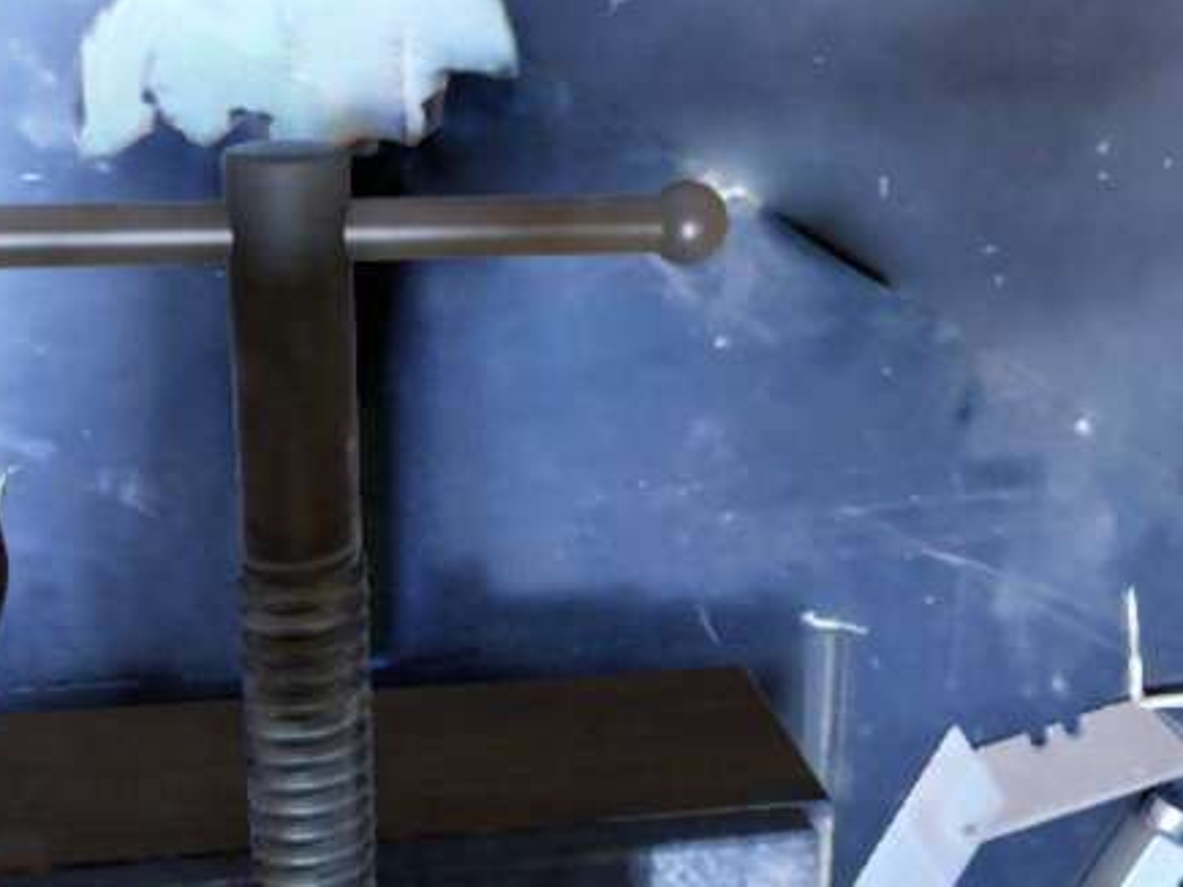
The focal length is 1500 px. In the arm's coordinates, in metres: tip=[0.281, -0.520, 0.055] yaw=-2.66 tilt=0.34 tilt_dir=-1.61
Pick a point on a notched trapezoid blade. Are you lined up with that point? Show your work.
Notched trapezoid blade: pixel (1037, 782)
Going straight down, the gripper lands at: (465, 197)
Gap right in the picture ≈ 0.100 m
Gap up in the picture ≈ -0.106 m
Picture right, in the arm's axes = (cos(yaw), sin(yaw)) = (cos(-2.66), sin(-2.66)) = (-0.886, -0.463)
Picture up, in the arm's axes = (-sin(yaw), cos(yaw)) = (0.463, -0.886)
Move = gap right × picture right + gap up × picture up = 0.100 × (-0.886, -0.463) + (-0.106) × (0.463, -0.886) = (-0.138, 0.048) m
New position = tip + move = (0.281, -0.520) + (-0.138, 0.048) = (0.143, -0.472) m
Length of the move = √((-0.138)² + 0.048²) = 0.146 m
Lined up (within 0.02 m)? 0.146 ≥ 0.02, so no
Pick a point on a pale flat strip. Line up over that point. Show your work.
Pale flat strip: pixel (912, 847)
Going straight down, the gripper lands at: (465, 197)
Gap right in the picture ≈ 0.078 m
Gap up in the picture ≈ -0.117 m
Picture right, in the arm's axes = (cos(yaw), sin(yaw)) = (cos(-2.66), sin(-2.66)) = (-0.886, -0.463)
Picture up, in the arm's axes = (-sin(yaw), cos(yaw)) = (0.463, -0.886)
Move = gap right × picture right + gap up × picture up = 0.078 × (-0.886, -0.463) + (-0.117) × (0.463, -0.886) = (-0.123, 0.068) m
New position = tip + move = (0.281, -0.520) + (-0.123, 0.068) = (0.158, -0.452) m
Length of the move = √((-0.123)² + 0.068²) = 0.141 m
Lined up before the move (within 0.02 m)? 0.141 ≥ 0.02, so no
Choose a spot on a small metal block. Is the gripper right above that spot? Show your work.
Small metal block: pixel (1154, 833)
Going straight down, the gripper lands at: (465, 197)
Gap right in the picture ≈ 0.120 m
Gap up in the picture ≈ -0.114 m
Picture right, in the arm's axes = (cos(yaw), sin(yaw)) = (cos(-2.66), sin(-2.66)) = (-0.886, -0.463)
Picture up, in the arm's axes = (-sin(yaw), cos(yaw)) = (0.463, -0.886)
Move = gap right × picture right + gap up × picture up = 0.120 × (-0.886, -0.463) + (-0.114) × (0.463, -0.886) = (-0.159, 0.045) m
New position = tip + move = (0.281, -0.520) + (-0.159, 0.045) = (0.122, -0.475) m
Length of the move = √((-0.159)² + 0.045²) = 0.165 m
Lined up (within 0.02 m)? 0.165 ≥ 0.02, so no
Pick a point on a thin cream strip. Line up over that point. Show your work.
Thin cream strip: pixel (1138, 695)
Going straight down, the gripper lands at: (465, 197)
Gap right in the picture ≈ 0.116 m
Gap up in the picture ≈ -0.090 m
Picture right, in the arm's axes = (cos(yaw), sin(yaw)) = (cos(-2.66), sin(-2.66)) = (-0.886, -0.463)
Picture up, in the arm's axes = (-sin(yaw), cos(yaw)) = (0.463, -0.886)
Move = gap right × picture right + gap up × picture up = 0.116 × (-0.886, -0.463) + (-0.090) × (0.463, -0.886) = (-0.144, 0.026) m
New position = tip + move = (0.281, -0.520) + (-0.144, 0.026) = (0.137, -0.494) m
Length of the move = √((-0.144)² + 0.026²) = 0.146 m
Lined up before the move (within 0.02 m)? 0.146 ≥ 0.02, so no
